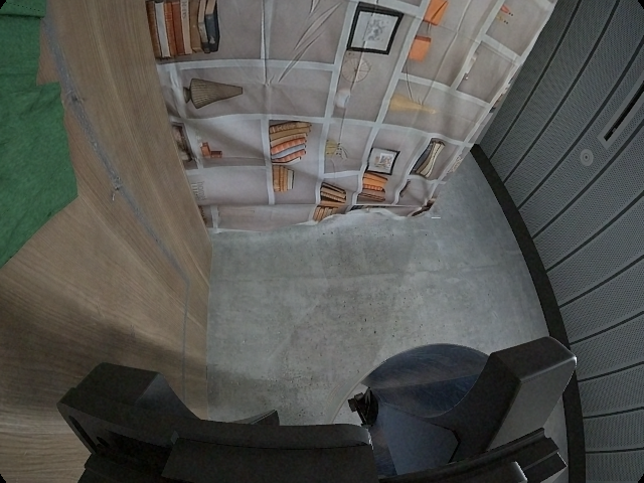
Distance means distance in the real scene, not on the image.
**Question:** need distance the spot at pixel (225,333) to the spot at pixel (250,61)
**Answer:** 81.5 cm

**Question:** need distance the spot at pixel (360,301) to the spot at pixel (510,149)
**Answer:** 135.8 cm

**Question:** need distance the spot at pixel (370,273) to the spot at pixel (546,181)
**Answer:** 112.6 cm

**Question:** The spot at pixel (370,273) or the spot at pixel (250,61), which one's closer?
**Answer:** the spot at pixel (250,61)

